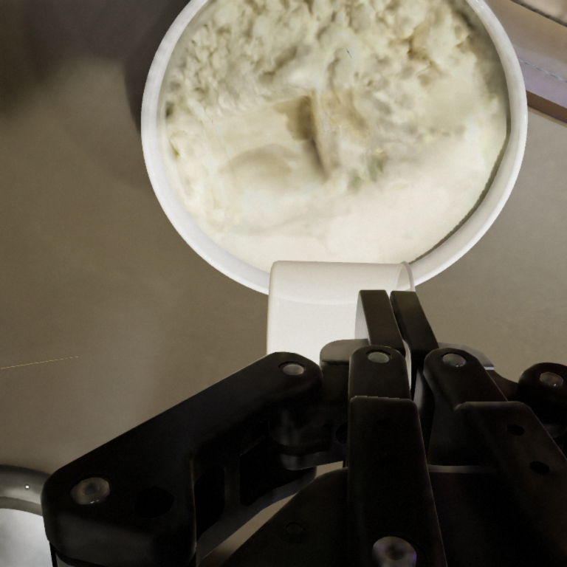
- How far from point (248, 502) is the white bowl @ (500, 198), in centimetres? Format: JSON
- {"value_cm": 20.1}
- How far from point (263, 128) is point (207, 286), in centimetres? Format: JSON
- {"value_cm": 13.8}
- How far from point (187, 551) is point (498, 525), in centimetres? Format: JSON
- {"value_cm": 4.5}
- How far from point (226, 438) is point (116, 362), in centimetres? Format: JSON
- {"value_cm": 35.0}
- Is distance camera to the white bowl @ (500, 198) smaller than 63 centimetres? Format: JSON
- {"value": true}
- Is point (116, 362) further away from the camera than point (187, 551)? Format: JSON
- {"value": true}
- More than 13 centimetres between the camera and point (263, 128)? Format: JSON
- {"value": true}
- what is distance of point (498, 525) to the camera
I need it in centimetres. Format: JSON
- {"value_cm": 8.9}
